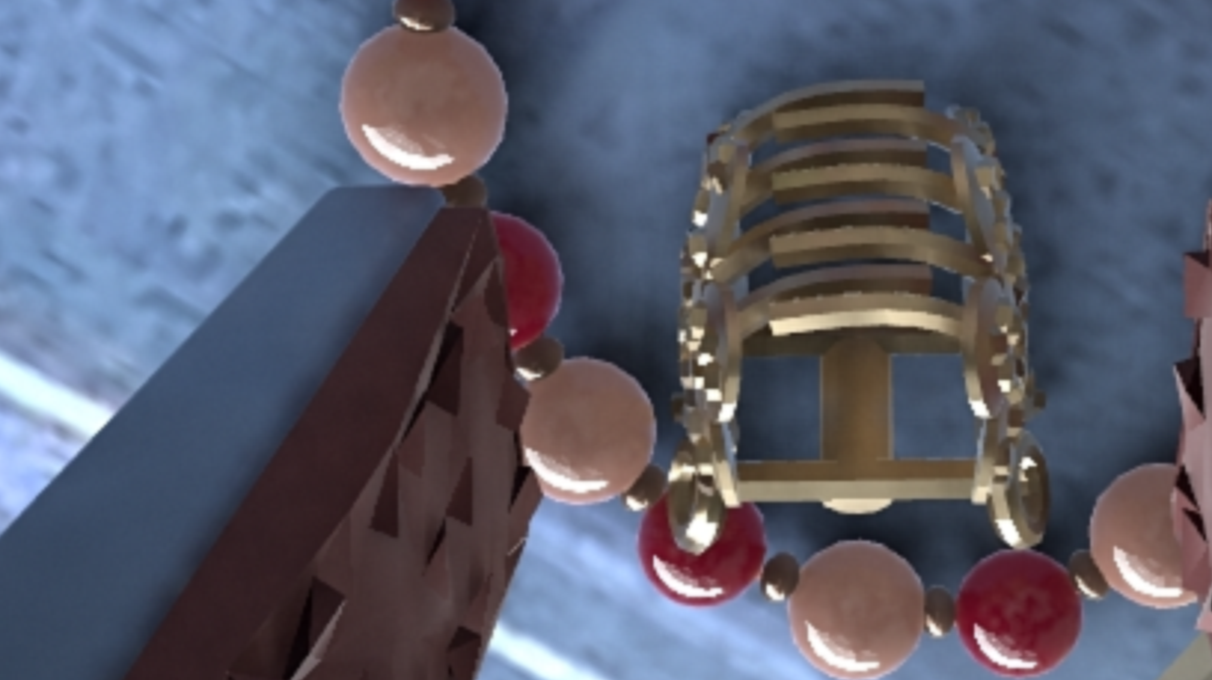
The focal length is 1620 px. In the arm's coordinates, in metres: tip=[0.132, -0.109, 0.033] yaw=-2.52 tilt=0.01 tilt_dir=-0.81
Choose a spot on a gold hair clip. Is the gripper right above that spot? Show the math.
Gold hair clip: pixel (854, 384)
Where the gripper would land: (855, 240)
Offset right in the picture ≈ -0.001 m
Offset up in the picture ≈ -0.007 m
Picture right, in the arm's axes = (cos(yaw), sin(yaw)) = (cos(-2.52), sin(-2.52)) = (-0.813, -0.582)
Picture up, in the arm's axes = (-sin(yaw), cos(yaw)) = (0.582, -0.813)
Move = offset right × picture right + offset up × picture up = -0.001 × (-0.813, -0.582) + (-0.007) × (0.582, -0.813) = (-0.003, 0.006) m
Target = tip + move = (0.132, -0.109) + (-0.003, 0.006) = (0.129, -0.103) m
Length of the move = √((-0.003)² + 0.006²) = 0.007 m
Lined up (within 0.02 m)? 0.007 < 0.02, so yes
